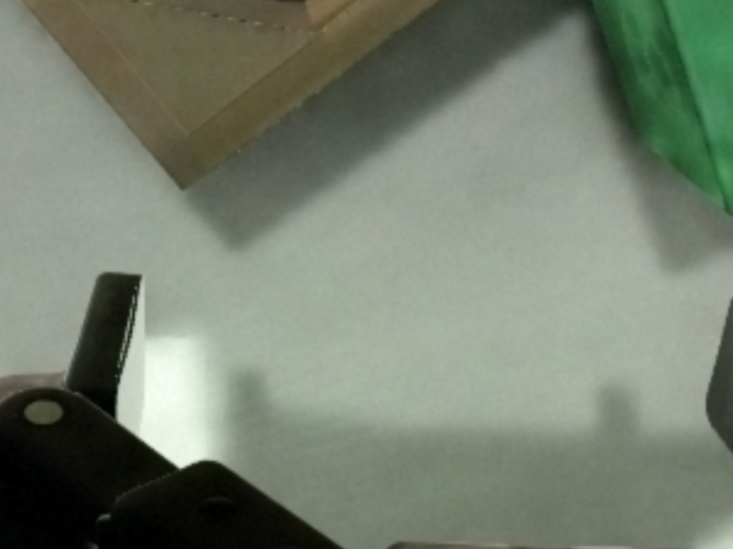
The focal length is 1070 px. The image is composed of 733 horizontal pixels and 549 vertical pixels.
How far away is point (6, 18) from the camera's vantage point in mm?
240

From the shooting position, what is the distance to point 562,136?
0.874ft

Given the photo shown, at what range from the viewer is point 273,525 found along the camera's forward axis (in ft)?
0.292

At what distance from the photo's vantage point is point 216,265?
0.270 meters

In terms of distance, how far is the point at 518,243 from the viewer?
0.907ft

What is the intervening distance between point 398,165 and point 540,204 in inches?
1.46

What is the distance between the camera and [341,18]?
7.72 inches

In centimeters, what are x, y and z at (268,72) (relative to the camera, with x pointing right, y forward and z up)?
(-1.8, 19.9, 3.7)

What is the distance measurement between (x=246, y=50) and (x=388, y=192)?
79 millimetres

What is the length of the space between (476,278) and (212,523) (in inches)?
7.73

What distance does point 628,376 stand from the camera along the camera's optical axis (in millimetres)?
295

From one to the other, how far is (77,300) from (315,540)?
7.70 inches

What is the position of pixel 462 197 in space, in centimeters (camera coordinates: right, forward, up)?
(2.3, 27.0, 1.9)

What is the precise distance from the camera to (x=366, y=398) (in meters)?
0.290

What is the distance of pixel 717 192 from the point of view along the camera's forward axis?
22.5cm

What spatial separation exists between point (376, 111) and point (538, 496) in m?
0.122

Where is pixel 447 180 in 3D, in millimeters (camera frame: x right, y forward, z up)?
(19, 268, 23)

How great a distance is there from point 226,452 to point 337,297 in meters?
0.055
